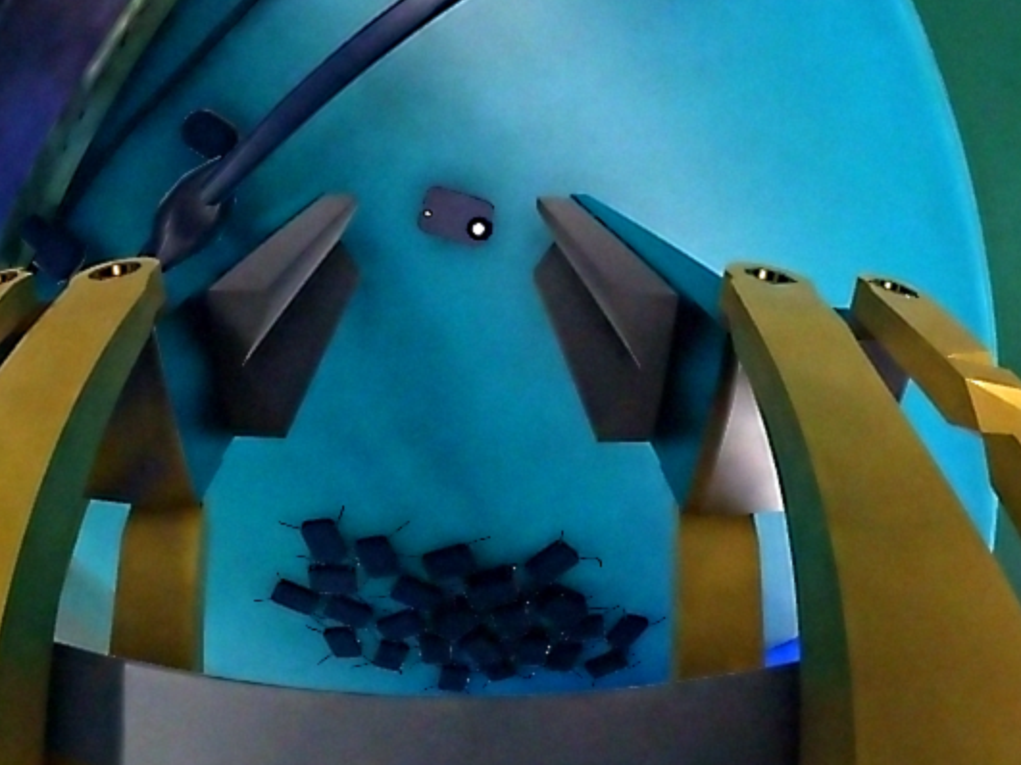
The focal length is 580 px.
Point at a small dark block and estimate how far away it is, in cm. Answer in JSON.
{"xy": [458, 220], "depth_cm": 14.5}
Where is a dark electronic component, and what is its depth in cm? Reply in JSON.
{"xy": [323, 533], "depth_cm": 19.3}
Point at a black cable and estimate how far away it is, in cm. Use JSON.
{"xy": [177, 239], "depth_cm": 11.7}
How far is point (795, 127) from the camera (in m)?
0.133
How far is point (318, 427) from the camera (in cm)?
17.9
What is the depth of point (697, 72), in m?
0.129
